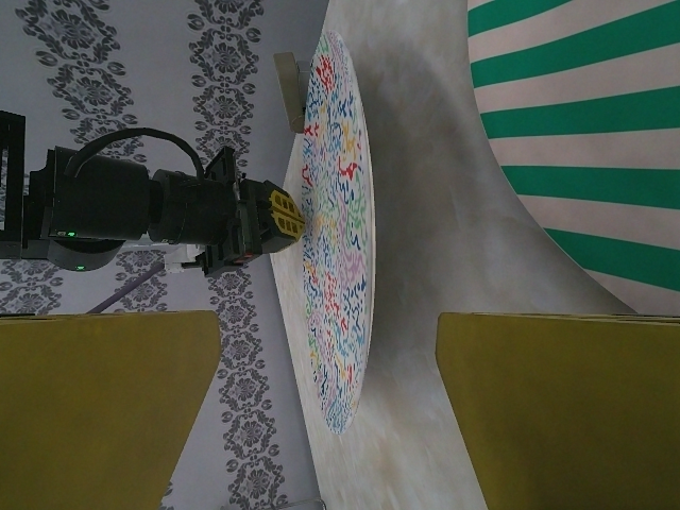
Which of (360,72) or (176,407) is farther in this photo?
(360,72)

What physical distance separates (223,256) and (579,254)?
24.0 cm

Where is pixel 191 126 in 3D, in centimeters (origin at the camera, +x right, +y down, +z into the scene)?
(-19.1, -16.5, 39.1)

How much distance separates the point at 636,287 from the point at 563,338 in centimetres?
6.7

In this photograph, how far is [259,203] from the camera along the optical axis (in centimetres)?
27.3

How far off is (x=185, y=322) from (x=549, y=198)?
0.366 feet

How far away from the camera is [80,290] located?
451 mm

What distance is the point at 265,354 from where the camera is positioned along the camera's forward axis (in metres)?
0.49

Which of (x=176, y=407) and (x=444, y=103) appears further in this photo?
(x=444, y=103)

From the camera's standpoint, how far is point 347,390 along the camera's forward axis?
0.556 feet

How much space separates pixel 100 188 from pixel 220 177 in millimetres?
96

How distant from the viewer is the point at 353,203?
0.504ft

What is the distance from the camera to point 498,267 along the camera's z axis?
0.417 ft

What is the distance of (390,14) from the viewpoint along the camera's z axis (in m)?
0.18

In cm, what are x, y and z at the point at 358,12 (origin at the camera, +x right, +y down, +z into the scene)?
(1.3, -16.8, 20.9)

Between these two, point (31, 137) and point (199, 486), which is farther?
point (199, 486)

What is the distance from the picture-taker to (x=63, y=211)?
0.587 feet
